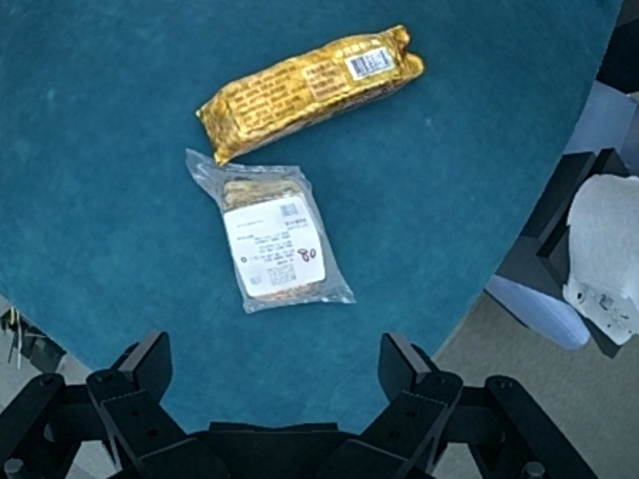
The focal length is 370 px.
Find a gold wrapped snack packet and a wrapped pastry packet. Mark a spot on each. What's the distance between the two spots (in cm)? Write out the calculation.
Gold wrapped snack packet: at (270, 90), depth ≈ 26.4 cm
Wrapped pastry packet: at (280, 239), depth ≈ 27.7 cm
Difference across the image ≈ 11.5 cm
Depth difference = 27.7 - 26.4 = 1.3 cm
Total distance = √(difference across the image² + depth difference²) = √(11.5² + 1.3²) = 11.6 cm
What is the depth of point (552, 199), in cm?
34.4
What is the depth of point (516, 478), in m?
0.06
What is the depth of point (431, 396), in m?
0.09
